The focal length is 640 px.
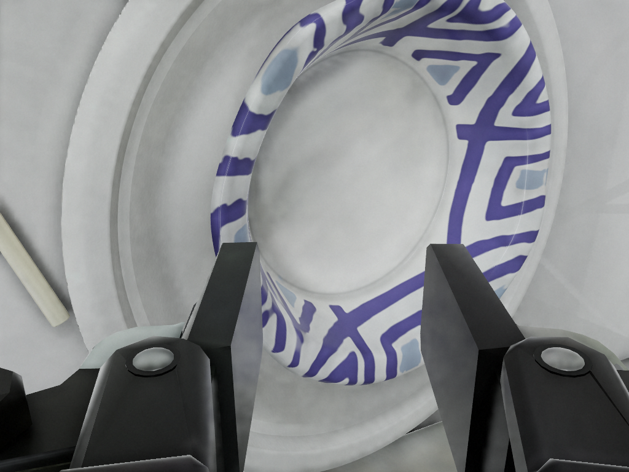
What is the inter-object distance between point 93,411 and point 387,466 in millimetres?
254

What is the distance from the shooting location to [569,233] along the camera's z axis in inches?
13.86

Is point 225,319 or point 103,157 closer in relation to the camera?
point 225,319

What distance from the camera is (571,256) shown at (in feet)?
1.181

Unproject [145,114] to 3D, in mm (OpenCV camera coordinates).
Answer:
(-49, -35, 185)

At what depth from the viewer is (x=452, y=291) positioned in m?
0.092

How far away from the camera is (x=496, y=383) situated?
7.6cm

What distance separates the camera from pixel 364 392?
0.278 m

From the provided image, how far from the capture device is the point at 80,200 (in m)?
0.175

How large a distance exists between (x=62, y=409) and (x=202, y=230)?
15.4cm

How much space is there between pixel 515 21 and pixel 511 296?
13.1 centimetres

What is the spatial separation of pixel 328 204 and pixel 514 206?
0.079 metres

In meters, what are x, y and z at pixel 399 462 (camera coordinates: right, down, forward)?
(0.039, 0.105, 0.295)

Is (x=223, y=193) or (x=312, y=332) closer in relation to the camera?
(x=223, y=193)

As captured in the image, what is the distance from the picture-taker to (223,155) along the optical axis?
0.176 m

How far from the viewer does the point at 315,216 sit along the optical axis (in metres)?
0.244

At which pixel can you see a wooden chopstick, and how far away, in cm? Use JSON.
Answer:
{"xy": [58, 317], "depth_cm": 19.9}

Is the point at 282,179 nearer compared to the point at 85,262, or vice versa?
the point at 85,262
